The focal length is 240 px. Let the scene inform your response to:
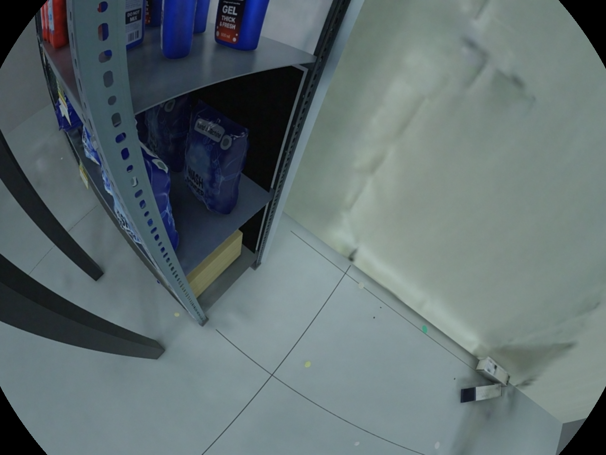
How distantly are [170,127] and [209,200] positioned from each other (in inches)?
8.61

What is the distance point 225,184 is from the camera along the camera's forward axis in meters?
0.488

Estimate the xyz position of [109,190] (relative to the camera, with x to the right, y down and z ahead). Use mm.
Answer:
(-488, -94, 448)

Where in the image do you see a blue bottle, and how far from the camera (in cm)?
(184, 11), 17.3 cm

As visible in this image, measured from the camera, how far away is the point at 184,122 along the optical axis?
501 millimetres

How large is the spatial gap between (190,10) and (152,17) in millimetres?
319

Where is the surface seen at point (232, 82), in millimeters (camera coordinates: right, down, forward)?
(-166, -341, 466)

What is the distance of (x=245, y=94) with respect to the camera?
0.470 metres

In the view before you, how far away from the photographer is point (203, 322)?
32.48 inches

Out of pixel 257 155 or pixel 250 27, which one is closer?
pixel 250 27

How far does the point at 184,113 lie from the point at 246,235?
0.517 m

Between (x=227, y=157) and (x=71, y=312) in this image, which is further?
(x=227, y=157)

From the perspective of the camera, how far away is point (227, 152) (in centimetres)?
43.5

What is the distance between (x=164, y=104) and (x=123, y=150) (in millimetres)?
236

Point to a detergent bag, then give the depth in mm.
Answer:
(206, 145), 439 mm

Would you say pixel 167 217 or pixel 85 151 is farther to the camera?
pixel 85 151

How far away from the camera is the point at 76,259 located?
60.0cm

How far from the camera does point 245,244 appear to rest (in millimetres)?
953

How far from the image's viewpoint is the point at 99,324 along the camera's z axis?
1.073ft
